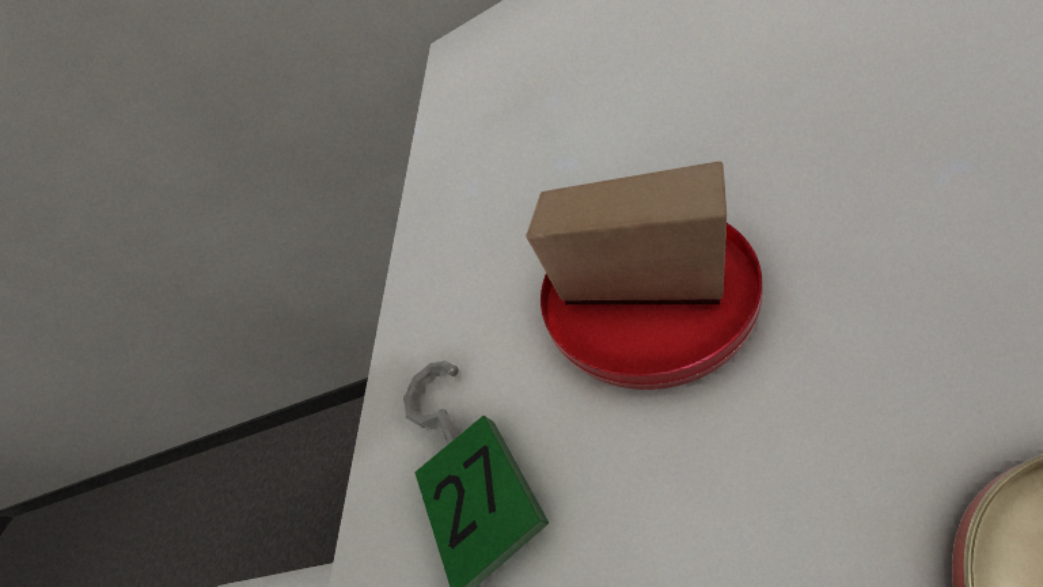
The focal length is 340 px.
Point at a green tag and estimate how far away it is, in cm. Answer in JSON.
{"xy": [476, 537], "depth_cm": 8.4}
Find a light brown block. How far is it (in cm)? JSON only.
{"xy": [668, 247], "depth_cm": 7.8}
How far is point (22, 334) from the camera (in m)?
0.787
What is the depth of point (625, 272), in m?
0.089
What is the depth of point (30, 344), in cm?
81.3
